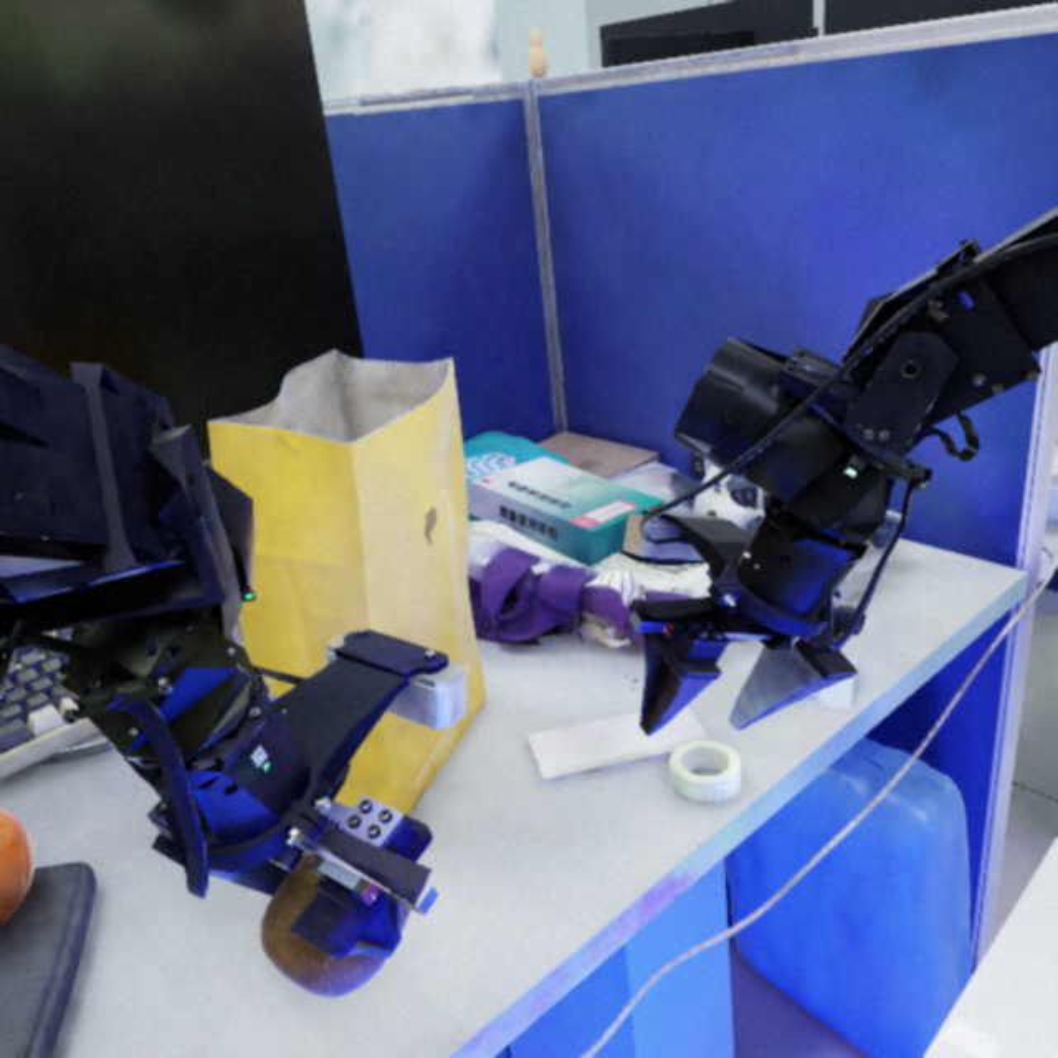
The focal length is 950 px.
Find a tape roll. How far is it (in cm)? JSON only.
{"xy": [691, 791], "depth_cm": 61.1}
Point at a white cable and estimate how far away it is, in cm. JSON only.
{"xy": [734, 928], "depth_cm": 61.5}
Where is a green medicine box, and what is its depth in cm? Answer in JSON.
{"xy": [562, 501], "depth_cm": 84.2}
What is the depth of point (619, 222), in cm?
106.3
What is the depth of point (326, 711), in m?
0.40
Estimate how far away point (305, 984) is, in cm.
41.3
